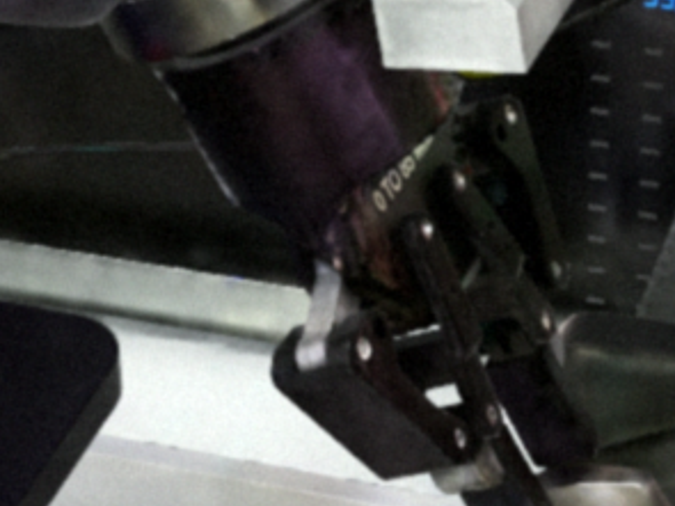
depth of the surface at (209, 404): 1.79 meters
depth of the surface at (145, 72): 1.72 meters
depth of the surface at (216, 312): 1.80 meters
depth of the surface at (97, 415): 0.95 meters
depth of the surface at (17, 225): 1.82 meters
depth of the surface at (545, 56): 1.63 meters
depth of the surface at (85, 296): 1.83 meters
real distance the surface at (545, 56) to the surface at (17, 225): 0.37 meters
